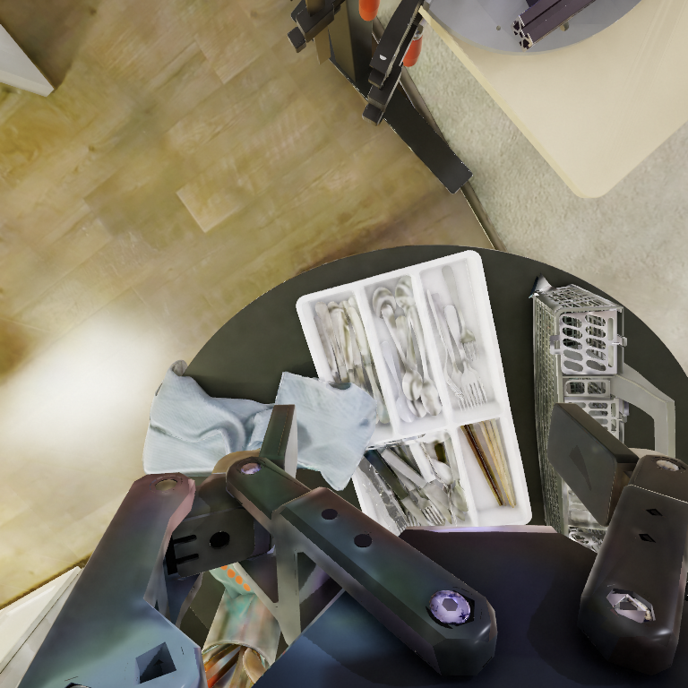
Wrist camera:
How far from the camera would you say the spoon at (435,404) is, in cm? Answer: 78.3 cm
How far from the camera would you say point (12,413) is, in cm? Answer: 169.0 cm
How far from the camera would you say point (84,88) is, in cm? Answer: 134.4 cm
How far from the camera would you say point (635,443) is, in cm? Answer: 80.0 cm
